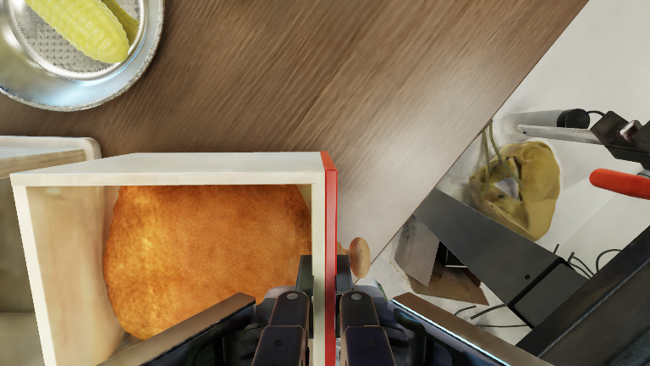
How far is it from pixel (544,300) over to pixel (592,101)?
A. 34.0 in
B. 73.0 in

A. 34.0 in

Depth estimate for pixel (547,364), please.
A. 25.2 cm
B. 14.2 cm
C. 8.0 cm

C. 8.0 cm

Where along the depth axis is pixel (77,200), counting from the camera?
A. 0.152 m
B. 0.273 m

A. 0.152 m

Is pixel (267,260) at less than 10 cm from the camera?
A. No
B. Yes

A. No

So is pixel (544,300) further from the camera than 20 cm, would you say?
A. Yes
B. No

A. Yes

